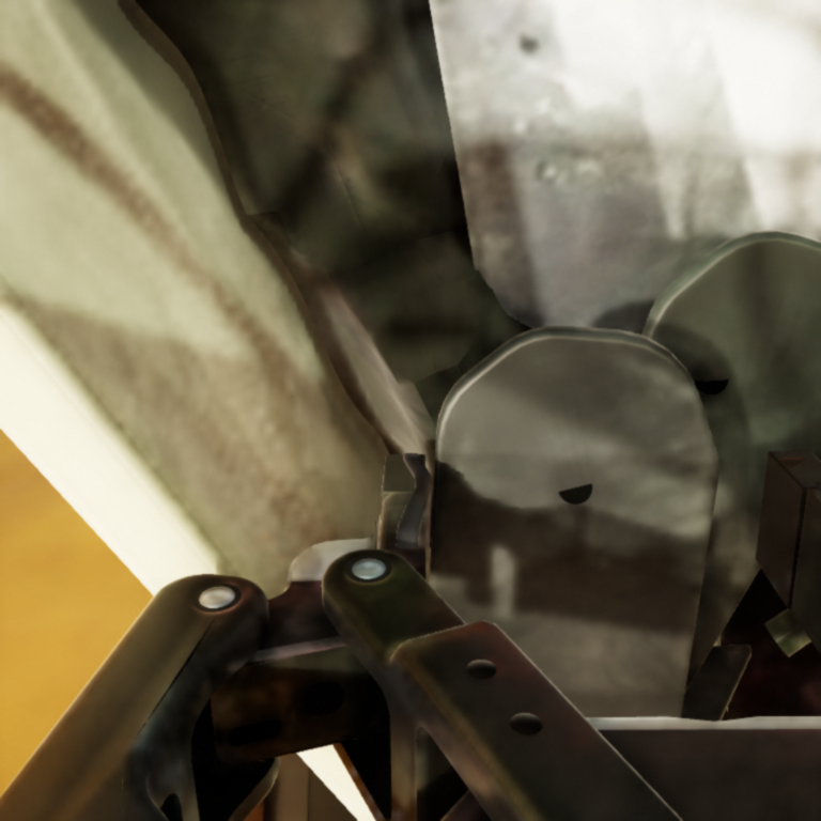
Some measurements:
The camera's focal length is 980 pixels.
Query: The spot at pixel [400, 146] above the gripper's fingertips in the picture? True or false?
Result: True
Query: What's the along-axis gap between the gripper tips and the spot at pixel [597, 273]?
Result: 0.018 m
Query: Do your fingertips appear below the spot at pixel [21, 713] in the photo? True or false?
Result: False
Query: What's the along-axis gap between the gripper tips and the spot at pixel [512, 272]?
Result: 0.016 m
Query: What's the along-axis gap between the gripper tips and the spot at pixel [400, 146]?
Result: 0.016 m
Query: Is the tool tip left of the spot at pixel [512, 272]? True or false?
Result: False
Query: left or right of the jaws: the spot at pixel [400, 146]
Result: Left
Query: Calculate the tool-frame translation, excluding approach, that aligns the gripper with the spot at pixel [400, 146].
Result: Left 0.033 m, then up 0.058 m
